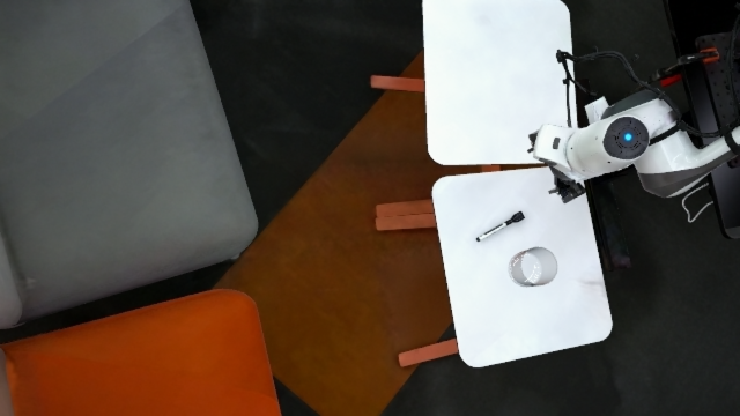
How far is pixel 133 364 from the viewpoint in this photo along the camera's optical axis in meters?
1.640

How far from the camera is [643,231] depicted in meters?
2.379

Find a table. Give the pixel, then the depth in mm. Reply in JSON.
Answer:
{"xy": [576, 311], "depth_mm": 1640}

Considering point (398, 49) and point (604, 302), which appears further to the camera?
point (398, 49)

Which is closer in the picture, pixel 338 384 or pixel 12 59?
pixel 12 59

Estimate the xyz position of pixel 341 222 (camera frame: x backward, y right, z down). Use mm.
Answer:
(-2231, -85, 43)

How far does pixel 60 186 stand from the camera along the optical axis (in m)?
1.682

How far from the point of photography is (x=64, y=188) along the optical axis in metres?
1.683

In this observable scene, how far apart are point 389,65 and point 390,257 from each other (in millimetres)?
606

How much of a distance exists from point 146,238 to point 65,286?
0.203 m

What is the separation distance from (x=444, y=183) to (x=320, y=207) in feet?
2.188

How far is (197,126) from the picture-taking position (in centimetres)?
175.7

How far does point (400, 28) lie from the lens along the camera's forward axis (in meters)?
2.364

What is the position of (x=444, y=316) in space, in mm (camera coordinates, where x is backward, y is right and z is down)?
(-2233, 224, 325)

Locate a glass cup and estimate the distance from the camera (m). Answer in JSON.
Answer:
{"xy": [527, 267], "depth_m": 1.635}

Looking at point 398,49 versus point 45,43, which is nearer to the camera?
point 45,43

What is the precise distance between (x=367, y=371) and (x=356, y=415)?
0.128m

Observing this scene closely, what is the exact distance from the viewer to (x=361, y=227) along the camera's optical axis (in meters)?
2.238

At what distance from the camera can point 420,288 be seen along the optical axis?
2235mm
